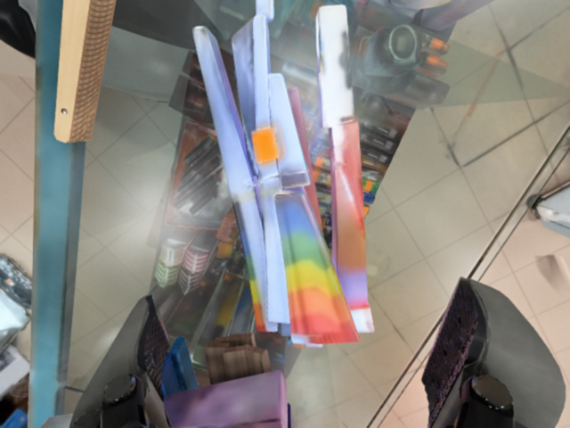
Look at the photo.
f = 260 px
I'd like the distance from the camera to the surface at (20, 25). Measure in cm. about 66.6 cm
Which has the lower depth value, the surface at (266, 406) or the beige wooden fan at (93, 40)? the beige wooden fan at (93, 40)
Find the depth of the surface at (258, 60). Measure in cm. about 14.3 cm
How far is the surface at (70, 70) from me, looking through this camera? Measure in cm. about 16.8 cm
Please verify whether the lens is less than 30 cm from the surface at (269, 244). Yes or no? yes
